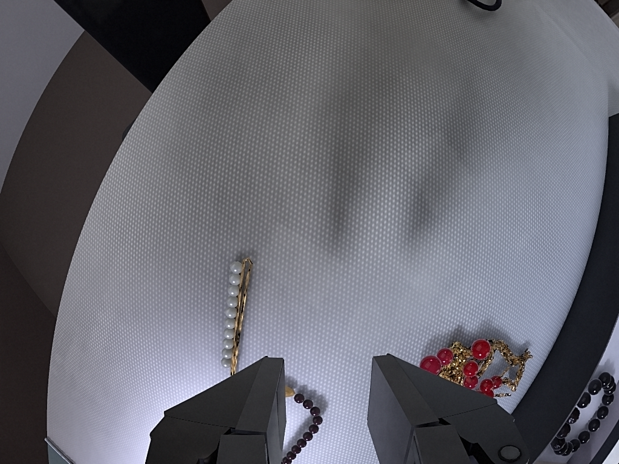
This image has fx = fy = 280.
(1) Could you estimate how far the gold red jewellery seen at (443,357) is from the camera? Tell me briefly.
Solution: Somewhere near 4.6 inches.
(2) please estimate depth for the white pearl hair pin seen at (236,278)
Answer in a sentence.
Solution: That's 4.8 inches.
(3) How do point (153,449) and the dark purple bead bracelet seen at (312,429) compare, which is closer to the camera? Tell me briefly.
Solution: Point (153,449), by the look of it.
